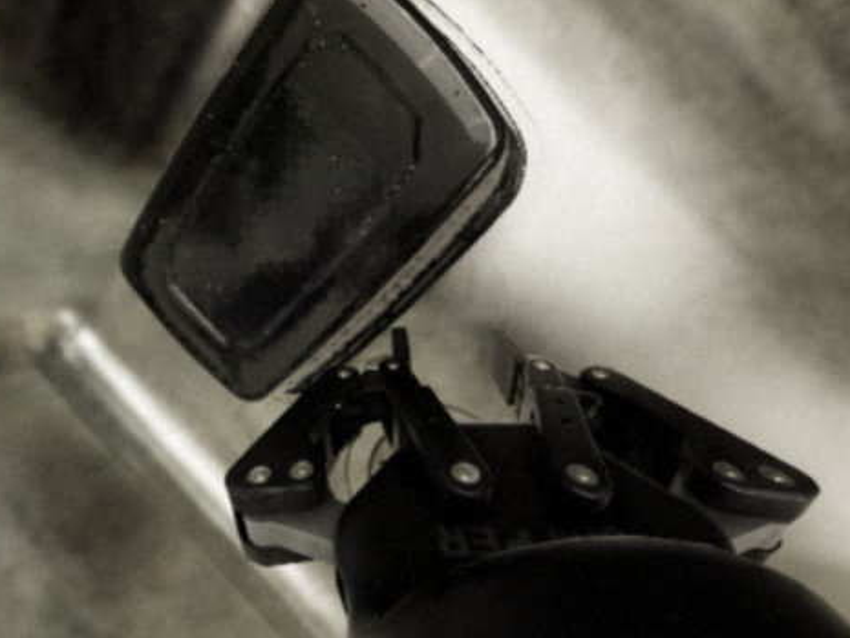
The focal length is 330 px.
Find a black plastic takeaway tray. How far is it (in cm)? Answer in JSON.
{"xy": [251, 172], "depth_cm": 14.5}
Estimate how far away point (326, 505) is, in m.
0.080
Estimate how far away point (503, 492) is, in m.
0.075
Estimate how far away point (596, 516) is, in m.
0.070
